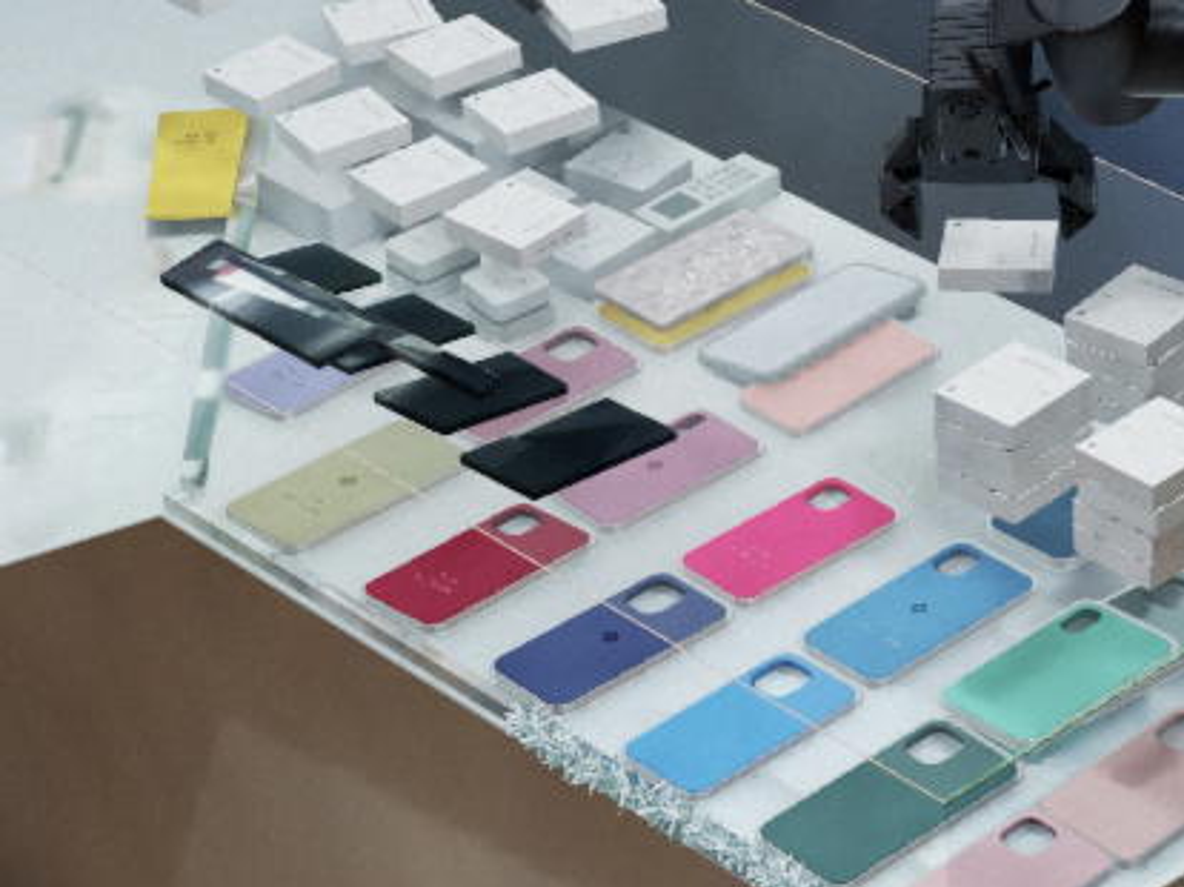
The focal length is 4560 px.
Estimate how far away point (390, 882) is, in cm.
350.3
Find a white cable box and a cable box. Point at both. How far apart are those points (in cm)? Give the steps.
White cable box: at (1002, 253), depth ≈ 321.6 cm
Cable box: at (1033, 476), depth ≈ 296.4 cm
Offset in the image plane ≈ 16.0 cm
Depth offset = 321.6 - 296.4 = 25.2 cm
Total distance = sqrt(offset in the image plane^2 + depth offset^2) = sqrt(16.0^2 + 25.2^2) = 29.9 cm
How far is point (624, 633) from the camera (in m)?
3.151
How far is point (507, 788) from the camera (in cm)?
327.8
